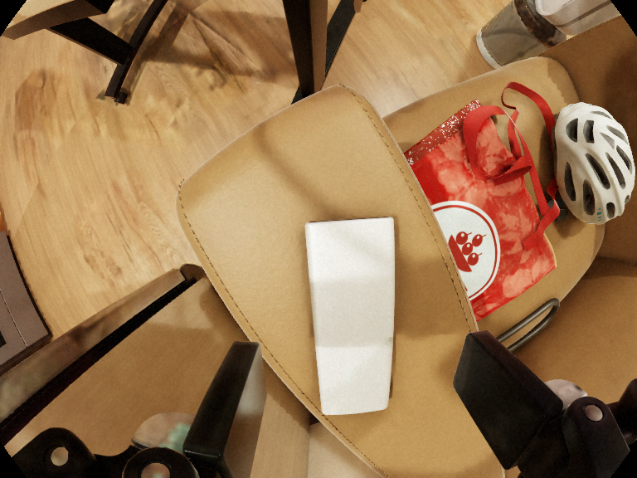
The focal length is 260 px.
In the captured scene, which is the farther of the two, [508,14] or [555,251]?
[508,14]

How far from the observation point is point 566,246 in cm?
34.7

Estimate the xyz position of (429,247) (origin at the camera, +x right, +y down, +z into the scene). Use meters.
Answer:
(0.046, 0.004, 0.101)

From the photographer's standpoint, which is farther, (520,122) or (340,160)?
(520,122)

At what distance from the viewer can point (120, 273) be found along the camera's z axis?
83.0cm

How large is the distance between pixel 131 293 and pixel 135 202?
0.426m

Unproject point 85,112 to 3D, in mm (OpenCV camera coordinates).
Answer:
(-1012, -550, 709)

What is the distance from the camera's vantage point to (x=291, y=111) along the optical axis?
9.8 cm

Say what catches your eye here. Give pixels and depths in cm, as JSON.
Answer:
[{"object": "red bag", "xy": [487, 205], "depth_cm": 29.1}, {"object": "white rectangular block", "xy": [360, 313], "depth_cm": 9.5}, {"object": "white bike helmet", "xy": [595, 156], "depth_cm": 20.6}]

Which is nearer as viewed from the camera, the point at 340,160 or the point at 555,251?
the point at 340,160

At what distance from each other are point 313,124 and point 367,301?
7.1cm

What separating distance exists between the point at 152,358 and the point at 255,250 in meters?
0.547

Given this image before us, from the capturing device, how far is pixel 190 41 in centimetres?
67.3

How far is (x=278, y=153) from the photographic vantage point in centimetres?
9.5

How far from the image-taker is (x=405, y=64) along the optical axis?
0.692 m

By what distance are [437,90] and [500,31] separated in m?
0.343

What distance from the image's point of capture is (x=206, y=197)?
99 mm

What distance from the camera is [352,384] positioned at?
10.1 cm
